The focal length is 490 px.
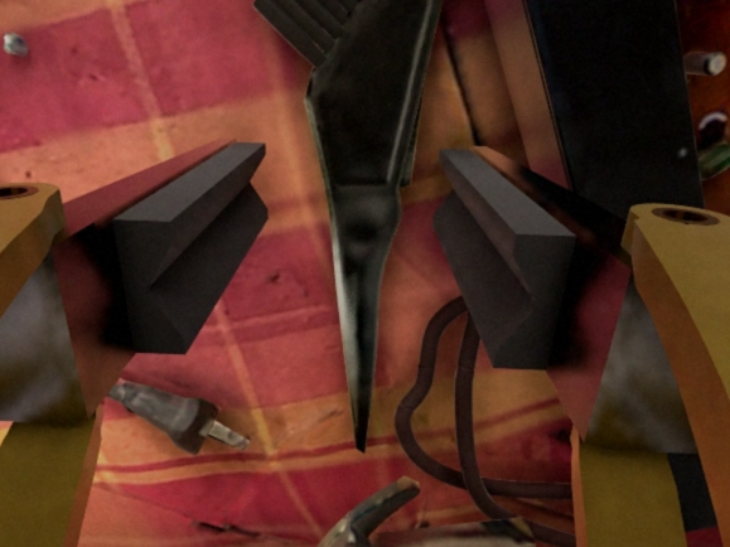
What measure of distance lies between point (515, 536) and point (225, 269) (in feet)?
0.310

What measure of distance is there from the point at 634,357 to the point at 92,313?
6.1 centimetres

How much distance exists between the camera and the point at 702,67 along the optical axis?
10.7 centimetres

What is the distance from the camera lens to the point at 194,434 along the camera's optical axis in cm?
16.6

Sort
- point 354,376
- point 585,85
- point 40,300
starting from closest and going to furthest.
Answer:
point 40,300 < point 585,85 < point 354,376

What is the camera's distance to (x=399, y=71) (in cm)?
12.4

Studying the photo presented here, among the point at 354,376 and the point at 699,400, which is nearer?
the point at 699,400

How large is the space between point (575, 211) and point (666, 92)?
48 millimetres

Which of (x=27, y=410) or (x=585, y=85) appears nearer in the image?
(x=27, y=410)

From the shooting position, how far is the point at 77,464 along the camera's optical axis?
0.052 metres

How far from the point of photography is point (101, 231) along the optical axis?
59 millimetres

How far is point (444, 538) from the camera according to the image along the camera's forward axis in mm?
121

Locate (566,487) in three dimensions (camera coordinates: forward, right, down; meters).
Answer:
(0.174, 0.069, 0.074)

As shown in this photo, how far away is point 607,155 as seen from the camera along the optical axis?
0.104 m

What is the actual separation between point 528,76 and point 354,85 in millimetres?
42

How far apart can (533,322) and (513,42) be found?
2.80 inches

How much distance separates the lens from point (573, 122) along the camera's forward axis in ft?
0.332

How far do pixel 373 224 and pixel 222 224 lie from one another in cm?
5.3

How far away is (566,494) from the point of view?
17.3 centimetres

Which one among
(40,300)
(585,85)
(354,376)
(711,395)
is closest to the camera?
(711,395)

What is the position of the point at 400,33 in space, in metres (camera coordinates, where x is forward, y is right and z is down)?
(0.120, 0.008, -0.059)

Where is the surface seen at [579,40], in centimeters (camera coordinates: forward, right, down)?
(9.5, 4.0, -4.4)
